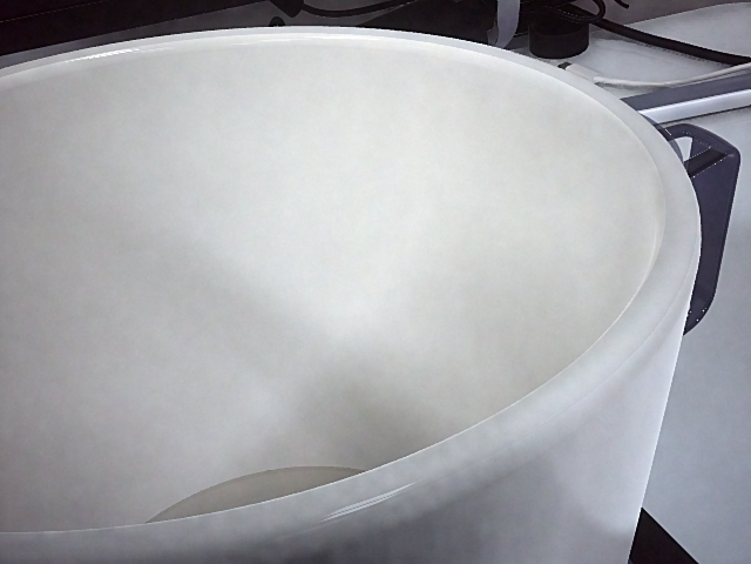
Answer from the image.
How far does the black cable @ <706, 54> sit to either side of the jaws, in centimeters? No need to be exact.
right by 22 centimeters
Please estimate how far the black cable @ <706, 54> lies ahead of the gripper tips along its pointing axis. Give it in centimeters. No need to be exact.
37 centimeters
